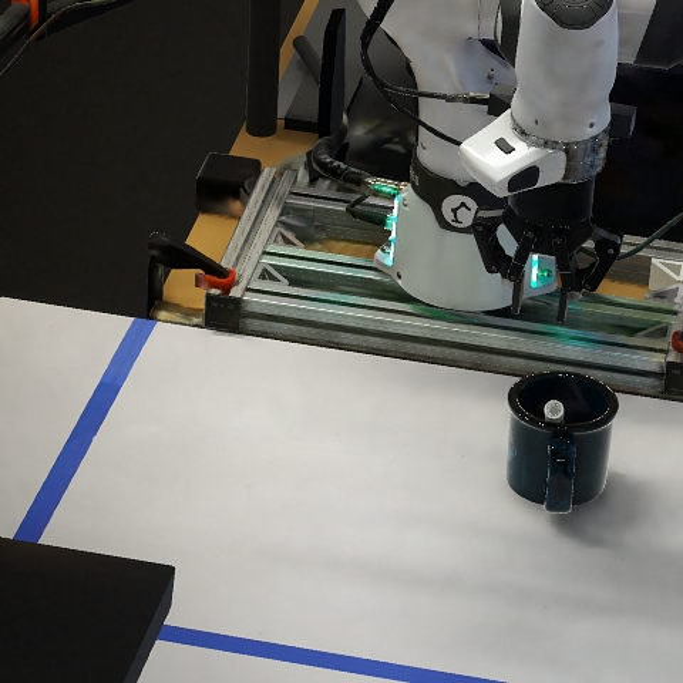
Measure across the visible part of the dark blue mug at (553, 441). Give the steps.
Actual size: about 9.8 cm
Edges: (508, 440), (611, 443)
Apparent size = sqrt((611 - 508)^2 + (443 - 440)^2) = 103 px
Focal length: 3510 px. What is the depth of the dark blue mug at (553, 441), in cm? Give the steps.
Depth = focal length * actual size / apparent size = 3510 * 9.8 / 103 = 334.0 cm
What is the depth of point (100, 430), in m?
3.378
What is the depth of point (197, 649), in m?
3.094
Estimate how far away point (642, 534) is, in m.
3.300
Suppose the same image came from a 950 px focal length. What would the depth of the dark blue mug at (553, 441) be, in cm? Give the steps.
Depth = focal length * actual size / apparent size = 950 * 9.8 / 103 = 90.4 cm
